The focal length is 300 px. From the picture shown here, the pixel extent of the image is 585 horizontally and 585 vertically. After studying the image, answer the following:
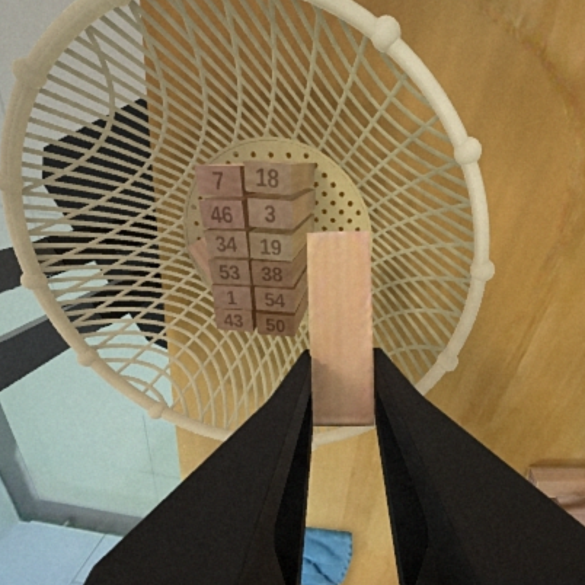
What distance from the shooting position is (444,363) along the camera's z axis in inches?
5.79

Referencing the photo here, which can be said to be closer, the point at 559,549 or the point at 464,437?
the point at 559,549

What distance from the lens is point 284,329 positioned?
0.169 meters

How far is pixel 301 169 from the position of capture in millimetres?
153

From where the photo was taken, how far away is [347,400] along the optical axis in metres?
0.100

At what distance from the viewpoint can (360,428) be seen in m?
0.182

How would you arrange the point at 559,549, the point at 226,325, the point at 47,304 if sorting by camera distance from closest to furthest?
the point at 559,549 → the point at 226,325 → the point at 47,304

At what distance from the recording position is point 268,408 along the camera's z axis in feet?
0.239

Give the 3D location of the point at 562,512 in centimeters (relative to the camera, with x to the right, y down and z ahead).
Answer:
(3.9, 3.1, 3.7)

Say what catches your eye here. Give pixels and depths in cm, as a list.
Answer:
- cream basket [34,73]: 14.2 cm
- standing block [271,172]: 13.5 cm
- tan block [342,400]: 10.0 cm

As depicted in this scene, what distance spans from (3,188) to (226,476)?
188mm

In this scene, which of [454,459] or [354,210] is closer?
[454,459]

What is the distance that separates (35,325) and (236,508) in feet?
1.575

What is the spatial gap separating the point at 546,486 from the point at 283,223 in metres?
0.330

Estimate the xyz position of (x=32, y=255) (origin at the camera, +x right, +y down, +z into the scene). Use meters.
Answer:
(-0.136, -0.023, 0.190)

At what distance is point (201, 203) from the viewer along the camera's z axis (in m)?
0.150

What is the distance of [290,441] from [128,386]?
0.183 metres

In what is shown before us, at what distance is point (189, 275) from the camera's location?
0.246 m
